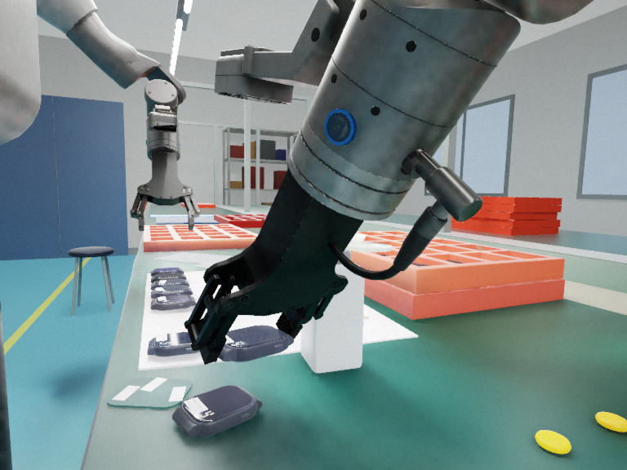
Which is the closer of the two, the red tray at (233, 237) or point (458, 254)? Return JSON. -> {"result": "point (458, 254)"}
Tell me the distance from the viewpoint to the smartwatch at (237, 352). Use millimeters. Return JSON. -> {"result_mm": 246}
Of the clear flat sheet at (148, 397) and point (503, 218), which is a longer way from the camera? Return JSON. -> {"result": "point (503, 218)"}
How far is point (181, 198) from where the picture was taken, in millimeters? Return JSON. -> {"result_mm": 696}
